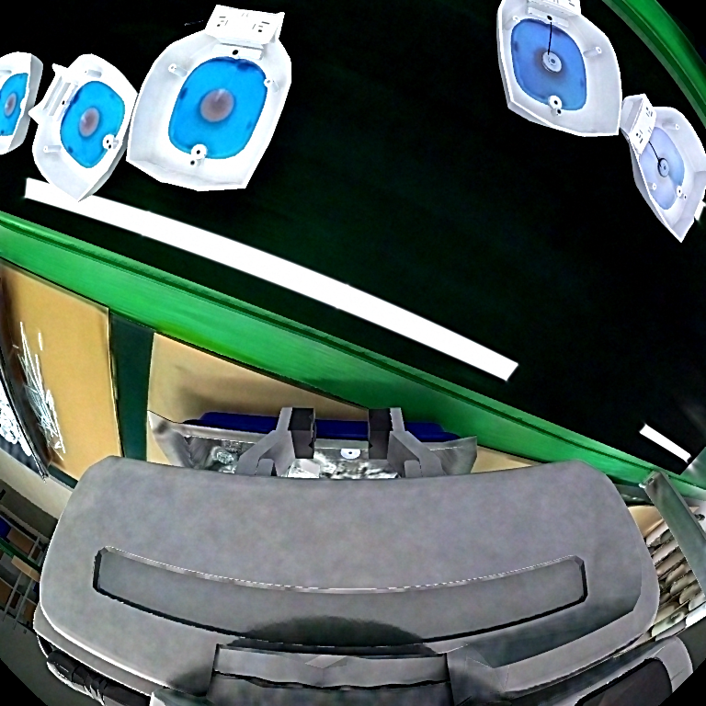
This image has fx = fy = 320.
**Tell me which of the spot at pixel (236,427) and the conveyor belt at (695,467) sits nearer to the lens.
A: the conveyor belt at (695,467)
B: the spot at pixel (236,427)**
B

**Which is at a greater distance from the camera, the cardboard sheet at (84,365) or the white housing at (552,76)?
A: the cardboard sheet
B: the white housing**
A

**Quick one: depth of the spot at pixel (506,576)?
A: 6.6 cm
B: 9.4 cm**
A

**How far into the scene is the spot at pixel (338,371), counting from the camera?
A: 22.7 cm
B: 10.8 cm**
A

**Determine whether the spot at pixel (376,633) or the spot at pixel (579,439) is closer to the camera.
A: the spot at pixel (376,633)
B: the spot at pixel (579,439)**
A

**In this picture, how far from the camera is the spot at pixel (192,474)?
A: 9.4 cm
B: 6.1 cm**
A

